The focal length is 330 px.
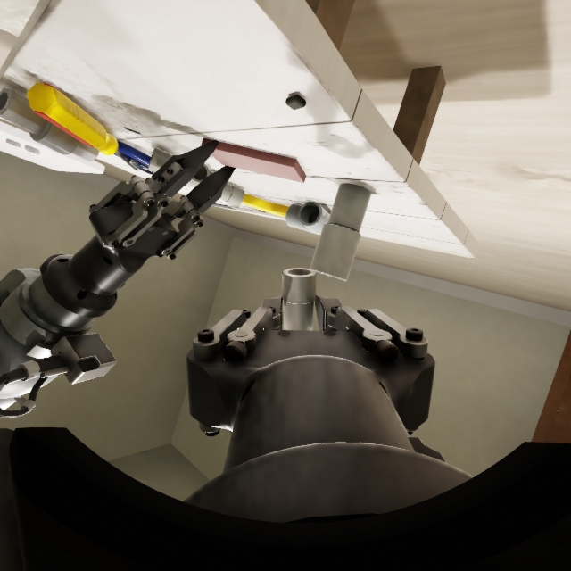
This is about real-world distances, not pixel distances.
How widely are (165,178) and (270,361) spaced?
21.1cm

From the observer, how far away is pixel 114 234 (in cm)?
26.9

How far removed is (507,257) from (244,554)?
4.991 feet

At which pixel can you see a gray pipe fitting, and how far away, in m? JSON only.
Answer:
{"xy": [302, 286], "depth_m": 0.215}

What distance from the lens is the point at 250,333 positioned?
12.9 centimetres

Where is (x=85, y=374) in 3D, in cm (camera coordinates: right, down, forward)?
(-18.6, 8.2, 30.8)

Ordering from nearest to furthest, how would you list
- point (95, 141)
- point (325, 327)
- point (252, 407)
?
point (252, 407), point (325, 327), point (95, 141)

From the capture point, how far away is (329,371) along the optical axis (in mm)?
87

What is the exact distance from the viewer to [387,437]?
6.7 cm

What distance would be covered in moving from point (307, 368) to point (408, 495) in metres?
0.051

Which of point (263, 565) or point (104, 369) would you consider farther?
point (104, 369)

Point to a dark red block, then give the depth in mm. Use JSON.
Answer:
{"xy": [256, 158], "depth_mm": 263}

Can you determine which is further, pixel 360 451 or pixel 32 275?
pixel 32 275

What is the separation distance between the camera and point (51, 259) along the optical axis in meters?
0.315

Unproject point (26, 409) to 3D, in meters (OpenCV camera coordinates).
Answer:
(-0.209, 0.101, 0.268)

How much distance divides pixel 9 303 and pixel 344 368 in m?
0.346

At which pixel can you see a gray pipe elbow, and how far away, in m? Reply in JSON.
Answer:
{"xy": [305, 218], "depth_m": 0.398}

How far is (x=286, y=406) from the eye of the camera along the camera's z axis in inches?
2.95

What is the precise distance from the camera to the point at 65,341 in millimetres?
310

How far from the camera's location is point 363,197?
274 mm
